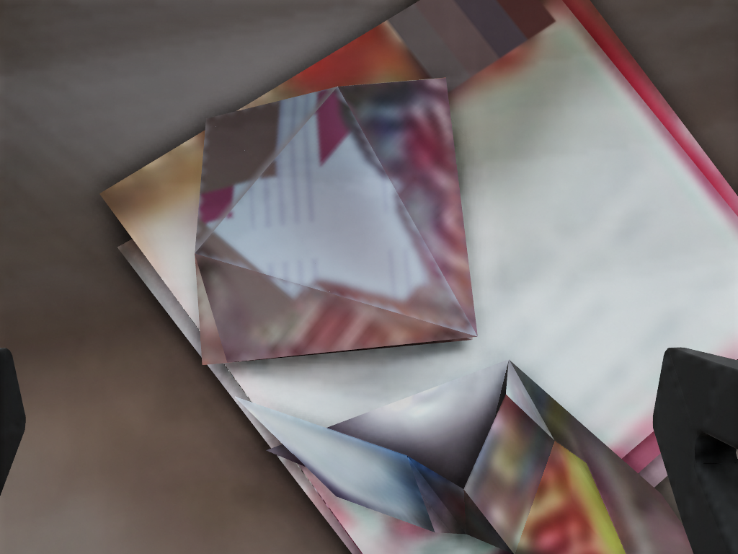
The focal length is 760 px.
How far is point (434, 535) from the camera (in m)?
0.205
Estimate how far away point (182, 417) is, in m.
0.214
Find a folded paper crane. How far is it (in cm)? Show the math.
Pixel: (512, 449)
Edge pixels: (464, 376), (464, 533)
Size in pixels = 533 - 376 = 157 px
True size ≈ 4.1 cm
Distance = focal length * true size / size in pixels = 760 * 4.1 / 157 = 19.8 cm
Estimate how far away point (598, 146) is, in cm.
21.3
